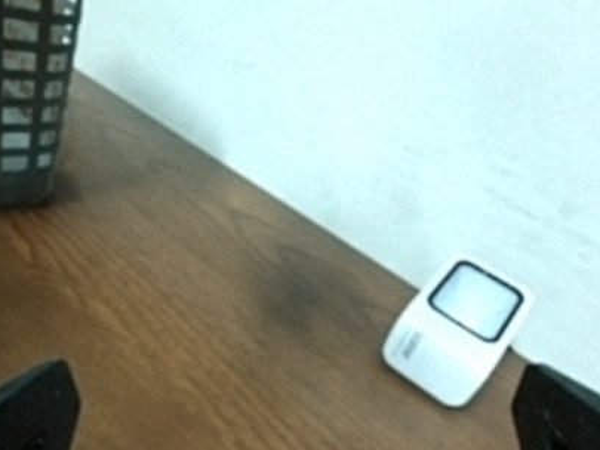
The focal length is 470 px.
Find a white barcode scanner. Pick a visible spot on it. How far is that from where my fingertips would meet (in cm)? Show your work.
Where the fingertips would meet: at (296, 386), depth ≈ 9.7 cm
White barcode scanner: at (476, 313), depth ≈ 44.1 cm
Forward = object depth - fingertip depth = 44.1 - 9.7 = 34.4 cm
Right of the fingertips ≈ 16.9 cm
Down from the fingertips ≈ -0.2 cm
Total distance = sqrt(forward^2 + right^2 + down^2) = sqrt(34.4^2 + 16.9^2 + (-0.2)^2) = 38.3 cm
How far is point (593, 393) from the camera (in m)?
0.078
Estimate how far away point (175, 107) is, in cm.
74.7
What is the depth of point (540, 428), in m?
0.088
